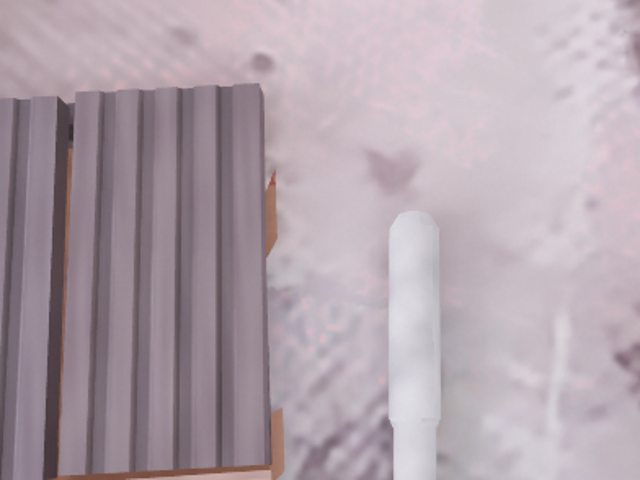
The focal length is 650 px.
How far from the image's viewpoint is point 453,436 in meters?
0.154

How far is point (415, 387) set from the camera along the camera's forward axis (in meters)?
0.146

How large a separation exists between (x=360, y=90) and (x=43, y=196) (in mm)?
85

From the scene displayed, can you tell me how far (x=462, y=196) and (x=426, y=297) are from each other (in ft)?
0.112

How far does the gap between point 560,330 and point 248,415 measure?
3.15 inches

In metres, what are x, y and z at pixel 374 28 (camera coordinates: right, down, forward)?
(0.016, -0.059, 0.187)

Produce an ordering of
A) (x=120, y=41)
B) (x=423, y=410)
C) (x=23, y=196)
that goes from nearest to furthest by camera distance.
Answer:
(x=423, y=410) < (x=23, y=196) < (x=120, y=41)

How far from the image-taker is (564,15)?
18.2 cm

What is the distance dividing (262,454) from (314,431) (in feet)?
0.057

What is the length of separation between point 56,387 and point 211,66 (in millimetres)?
94

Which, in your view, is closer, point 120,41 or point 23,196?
point 23,196

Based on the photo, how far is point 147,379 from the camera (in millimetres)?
154

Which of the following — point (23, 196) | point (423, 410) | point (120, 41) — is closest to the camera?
point (423, 410)

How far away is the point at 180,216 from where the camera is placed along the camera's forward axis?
164 millimetres

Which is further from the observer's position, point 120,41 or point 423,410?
point 120,41

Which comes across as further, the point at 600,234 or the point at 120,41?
the point at 120,41

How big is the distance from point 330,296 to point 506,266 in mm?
47

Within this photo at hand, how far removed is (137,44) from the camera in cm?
19.4

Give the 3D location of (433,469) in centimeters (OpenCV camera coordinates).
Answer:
(2.6, 5.3, 14.4)

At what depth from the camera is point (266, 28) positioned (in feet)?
0.626

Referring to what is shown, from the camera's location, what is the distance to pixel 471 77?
180 millimetres

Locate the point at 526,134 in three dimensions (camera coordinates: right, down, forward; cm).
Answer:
(5.6, -2.9, 17.3)

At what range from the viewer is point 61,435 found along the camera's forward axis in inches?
5.99
